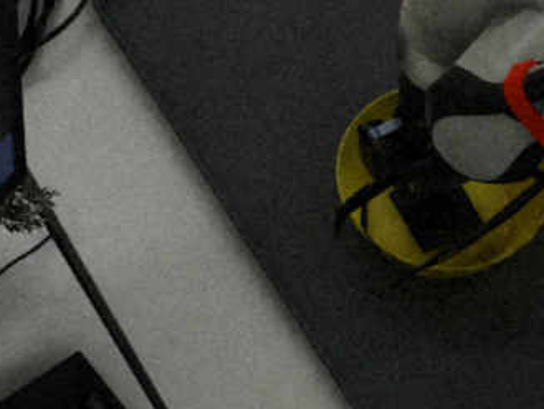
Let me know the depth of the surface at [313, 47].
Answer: 3.52m
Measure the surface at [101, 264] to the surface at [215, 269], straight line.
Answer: 0.09m
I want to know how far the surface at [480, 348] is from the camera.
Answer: 3.38m
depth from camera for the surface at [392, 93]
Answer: 3.42m
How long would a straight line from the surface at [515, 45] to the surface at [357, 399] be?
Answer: 0.40m
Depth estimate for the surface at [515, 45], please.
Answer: 3.09m
